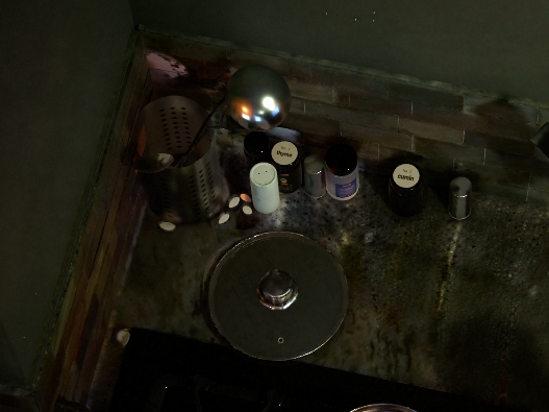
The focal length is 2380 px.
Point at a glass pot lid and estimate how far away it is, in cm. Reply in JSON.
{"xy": [302, 283], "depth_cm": 325.2}
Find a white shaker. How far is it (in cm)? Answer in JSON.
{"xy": [270, 201], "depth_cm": 329.1}
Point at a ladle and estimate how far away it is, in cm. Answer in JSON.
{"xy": [258, 94], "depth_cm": 307.3}
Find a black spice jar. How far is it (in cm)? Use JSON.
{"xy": [290, 165], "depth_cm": 325.7}
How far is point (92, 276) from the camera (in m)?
3.092
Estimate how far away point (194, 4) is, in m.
3.033
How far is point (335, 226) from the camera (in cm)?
331.6
